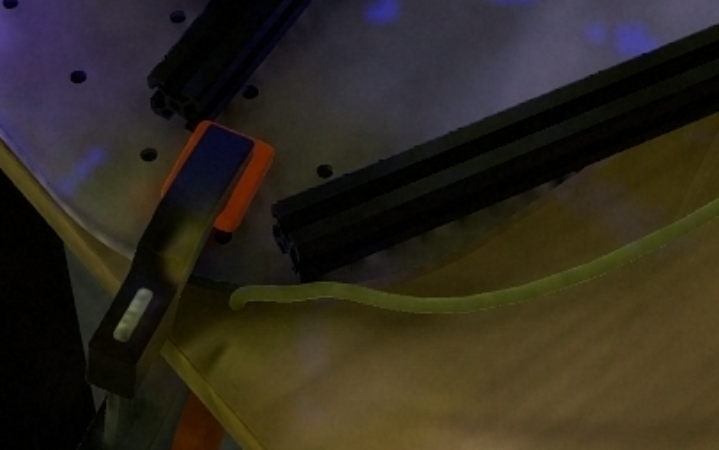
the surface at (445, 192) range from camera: 80.9 centimetres.
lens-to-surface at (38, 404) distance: 138.0 centimetres.
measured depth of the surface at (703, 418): 79.1 centimetres.
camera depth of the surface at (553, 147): 81.7 centimetres.
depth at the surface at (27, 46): 86.7 centimetres.
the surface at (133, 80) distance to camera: 85.9 centimetres.
